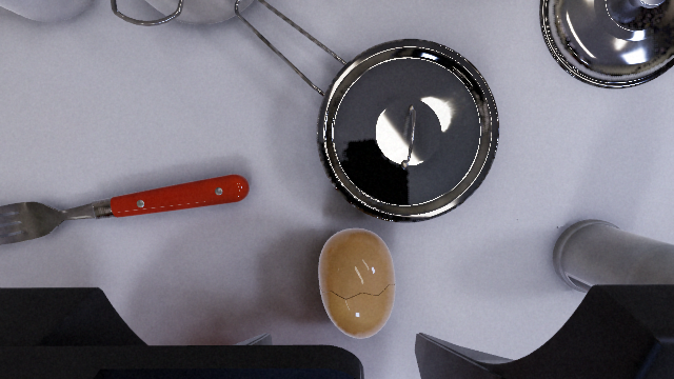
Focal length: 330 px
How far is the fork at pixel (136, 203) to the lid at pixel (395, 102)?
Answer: Looks like 17 cm.
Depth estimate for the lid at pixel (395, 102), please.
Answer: About 18 cm.
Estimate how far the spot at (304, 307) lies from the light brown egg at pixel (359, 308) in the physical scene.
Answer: 6 cm
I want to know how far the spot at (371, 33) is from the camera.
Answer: Close to 20 cm.
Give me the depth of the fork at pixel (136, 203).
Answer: I'd say 20 cm.
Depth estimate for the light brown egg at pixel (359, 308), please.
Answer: I'd estimate 17 cm.
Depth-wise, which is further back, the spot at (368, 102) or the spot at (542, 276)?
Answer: The spot at (542, 276) sits farther back.
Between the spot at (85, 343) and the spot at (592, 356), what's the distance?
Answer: Looks like 8 cm.
